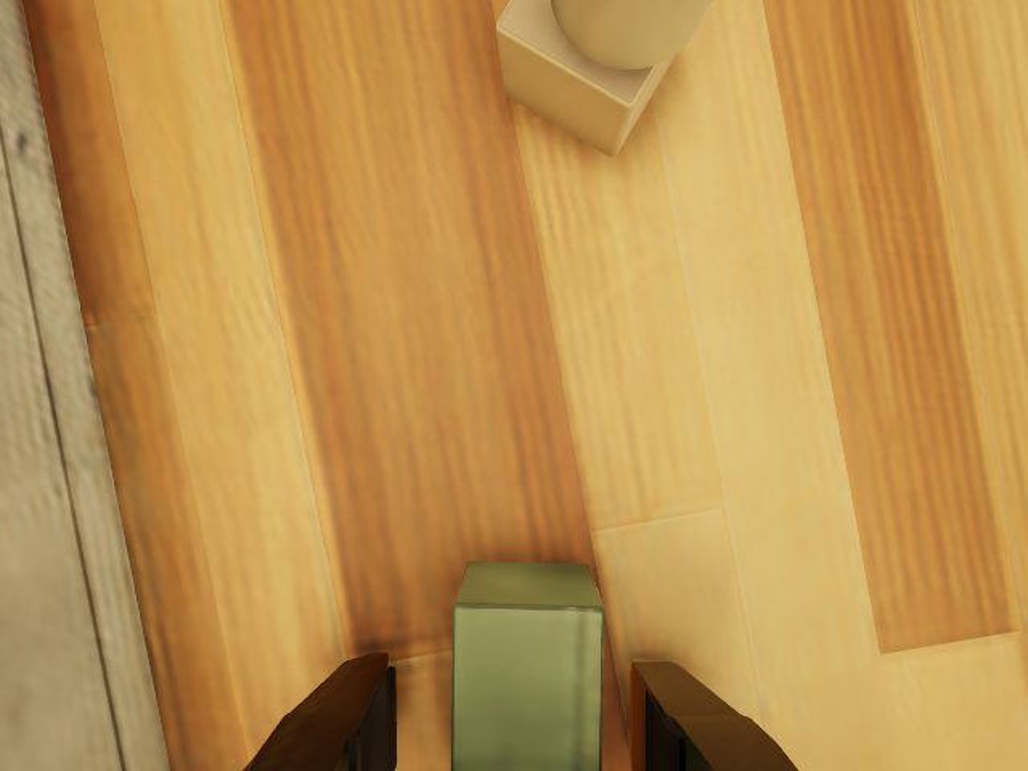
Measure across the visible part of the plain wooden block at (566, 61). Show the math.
Real span: about 3.3 cm
Endpoints: (498, 21), (644, 107)
Apparent span = sqrt((644 - 498)^2 + (107 - 21)^2) = 169 px
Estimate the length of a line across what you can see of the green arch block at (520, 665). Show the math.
Real span: about 2.8 cm
Endpoints: (451, 665), (603, 665)
Apparent span = 603 - 451 = 152 px
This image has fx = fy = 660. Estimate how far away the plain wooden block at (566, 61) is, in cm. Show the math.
Depth = focal length * real span / apparent span = 660 * 3.3 / 169 = 12.9 cm
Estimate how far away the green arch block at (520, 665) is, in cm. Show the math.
Depth = focal length * real span / apparent span = 660 * 2.8 / 152 = 12.2 cm
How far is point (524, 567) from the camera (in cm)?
14.7
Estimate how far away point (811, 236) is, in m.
0.148
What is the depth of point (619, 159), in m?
0.149
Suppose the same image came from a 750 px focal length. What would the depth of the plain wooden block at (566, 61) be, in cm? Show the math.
Depth = focal length * real span / apparent span = 750 * 3.3 / 169 = 14.6 cm
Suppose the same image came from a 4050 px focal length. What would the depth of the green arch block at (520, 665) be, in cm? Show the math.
Depth = focal length * real span / apparent span = 4050 * 2.8 / 152 = 74.6 cm
